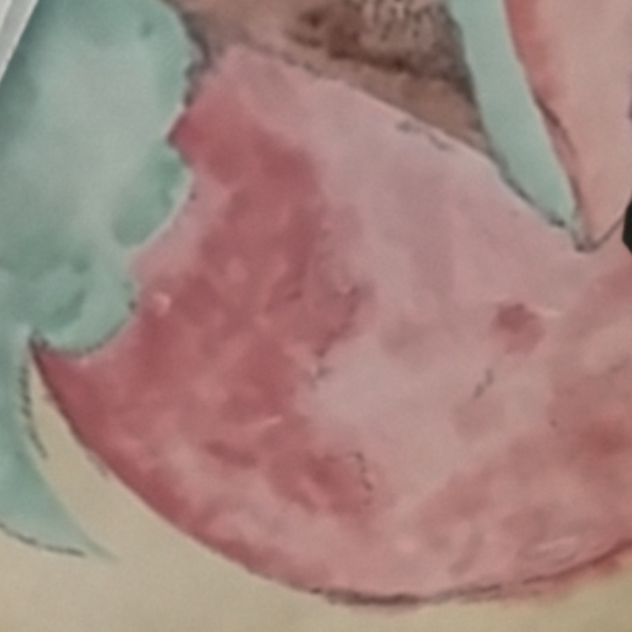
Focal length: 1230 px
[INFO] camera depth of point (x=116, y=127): 21 cm
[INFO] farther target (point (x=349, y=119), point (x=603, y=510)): point (x=603, y=510)
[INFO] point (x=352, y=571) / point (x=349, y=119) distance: 9 cm
